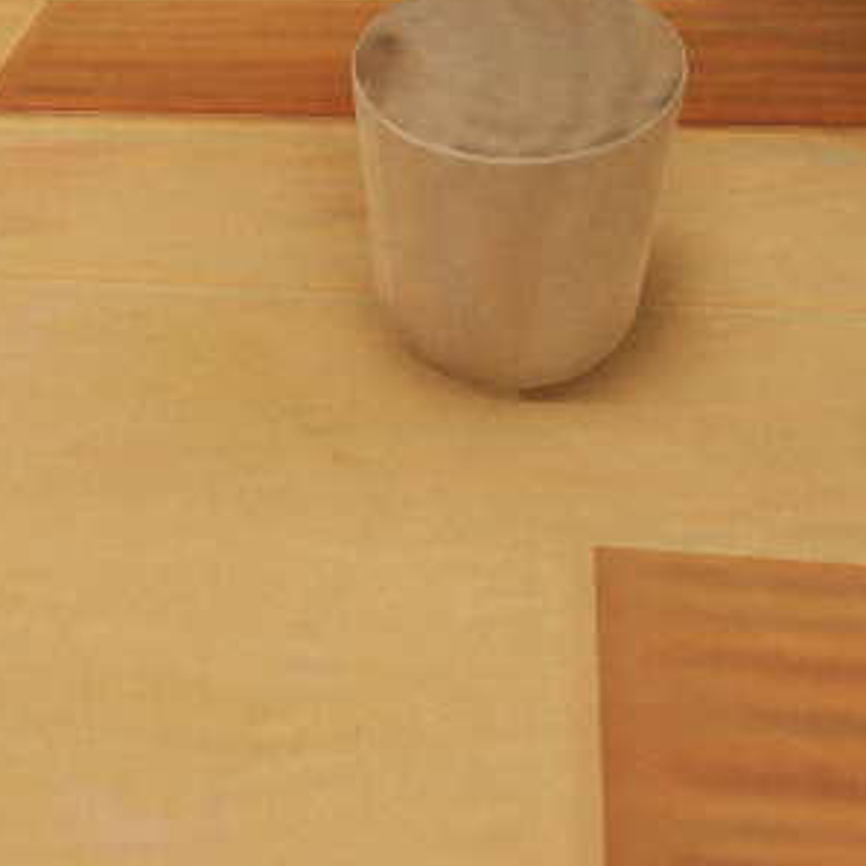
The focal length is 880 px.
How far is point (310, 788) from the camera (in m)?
0.067
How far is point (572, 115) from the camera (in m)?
0.069
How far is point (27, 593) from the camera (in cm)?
7.9
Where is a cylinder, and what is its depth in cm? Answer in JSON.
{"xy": [488, 176], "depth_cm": 6.8}
